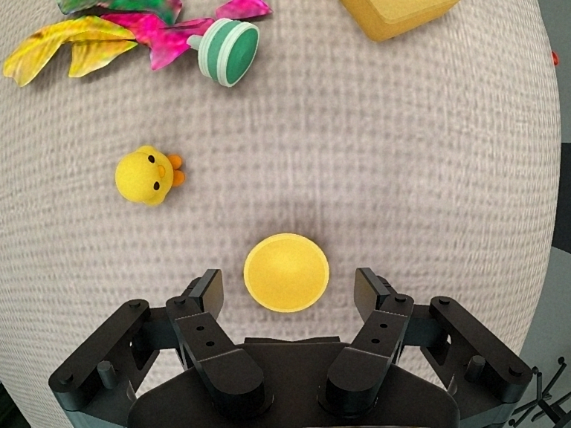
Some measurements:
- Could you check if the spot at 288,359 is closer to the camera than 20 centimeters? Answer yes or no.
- yes
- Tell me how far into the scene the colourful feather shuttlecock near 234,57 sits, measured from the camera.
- approx. 12.6 centimeters
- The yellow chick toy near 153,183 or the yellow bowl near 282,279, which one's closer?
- the yellow chick toy
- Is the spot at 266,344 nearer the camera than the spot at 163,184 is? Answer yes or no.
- yes
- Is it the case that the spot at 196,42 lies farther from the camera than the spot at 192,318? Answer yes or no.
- yes
